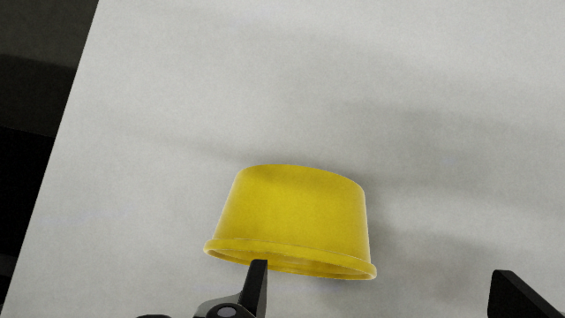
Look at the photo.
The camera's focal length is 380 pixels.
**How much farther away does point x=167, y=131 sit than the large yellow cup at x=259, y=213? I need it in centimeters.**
Seen from the camera, point x=167, y=131 lies further off than the large yellow cup at x=259, y=213 by about 9 centimeters.

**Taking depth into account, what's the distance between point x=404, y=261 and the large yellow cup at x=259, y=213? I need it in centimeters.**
As the crow flies, point x=404, y=261 to the large yellow cup at x=259, y=213 is 11 centimeters.

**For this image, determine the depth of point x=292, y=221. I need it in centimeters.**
Point x=292, y=221 is at a depth of 16 centimeters.

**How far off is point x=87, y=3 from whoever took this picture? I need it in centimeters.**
The estimated depth of point x=87, y=3 from the camera is 99 centimeters.

